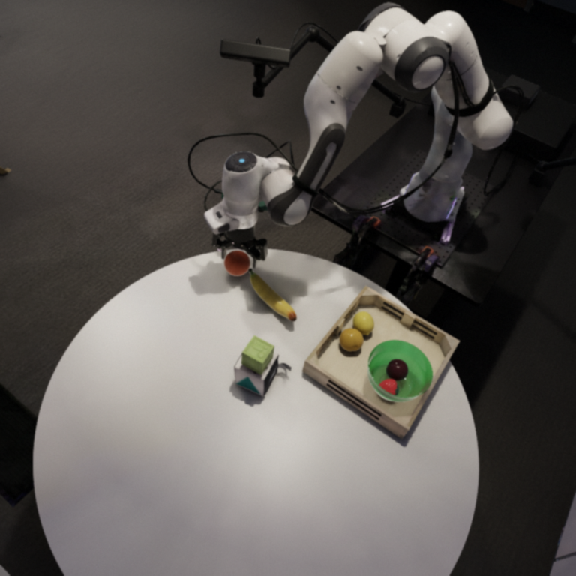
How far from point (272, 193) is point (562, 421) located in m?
1.684

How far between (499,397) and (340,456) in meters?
1.256

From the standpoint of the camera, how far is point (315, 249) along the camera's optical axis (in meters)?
2.467

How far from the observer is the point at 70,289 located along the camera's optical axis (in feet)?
7.100

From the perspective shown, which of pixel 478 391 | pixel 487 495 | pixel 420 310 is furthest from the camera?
pixel 420 310

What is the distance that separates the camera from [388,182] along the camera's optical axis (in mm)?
1607

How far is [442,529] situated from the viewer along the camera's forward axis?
1008 mm

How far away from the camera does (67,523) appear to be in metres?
0.943

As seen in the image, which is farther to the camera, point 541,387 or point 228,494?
point 541,387

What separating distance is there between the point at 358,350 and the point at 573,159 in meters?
0.937

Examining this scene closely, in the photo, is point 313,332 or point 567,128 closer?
point 313,332

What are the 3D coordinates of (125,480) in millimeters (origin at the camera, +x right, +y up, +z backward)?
(-336, -398, -1002)

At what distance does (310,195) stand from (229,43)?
1.475 feet

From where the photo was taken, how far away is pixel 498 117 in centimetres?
113.9

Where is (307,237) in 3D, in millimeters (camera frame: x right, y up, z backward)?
(103, 263, -2513)

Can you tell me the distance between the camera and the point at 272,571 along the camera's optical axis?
930 mm

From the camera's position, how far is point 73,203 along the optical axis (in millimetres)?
2487
